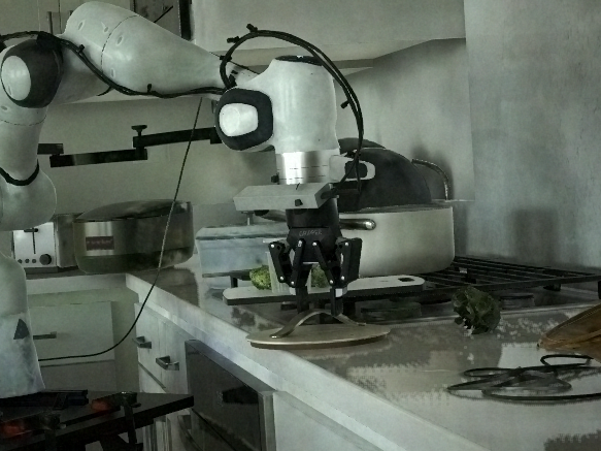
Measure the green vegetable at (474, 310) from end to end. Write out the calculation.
True span ~ 6.2 cm
Edge pixels: (453, 310), (498, 310)
Span in the image = 498 - 453 = 45 px
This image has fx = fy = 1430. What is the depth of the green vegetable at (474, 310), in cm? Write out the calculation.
Depth = focal length * true span / span in the image = 1430 * 6.2 / 45 = 197.0 cm
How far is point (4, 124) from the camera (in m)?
2.32
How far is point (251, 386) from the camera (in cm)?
220.6
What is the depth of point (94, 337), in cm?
378.6
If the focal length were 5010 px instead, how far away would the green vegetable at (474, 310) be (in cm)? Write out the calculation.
Depth = focal length * true span / span in the image = 5010 * 6.2 / 45 = 690.3 cm
